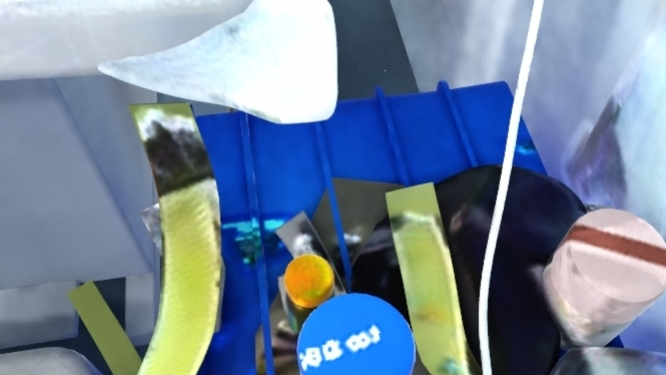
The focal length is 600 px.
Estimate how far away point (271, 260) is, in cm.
54.7
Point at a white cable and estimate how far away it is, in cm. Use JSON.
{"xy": [525, 65], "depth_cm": 40.8}
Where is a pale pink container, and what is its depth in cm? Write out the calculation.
Position in the image: (606, 259)
Edges: (552, 319), (652, 227)
Size in the image = √((652 - 552)² + (319 - 227)²) = 136 px
Physical size ≈ 10.9 cm
Distance from the camera = focal length × physical size / size in the image = 600 × 10.9 / 136 = 48.1 cm
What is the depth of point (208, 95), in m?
0.382
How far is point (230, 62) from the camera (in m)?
0.371
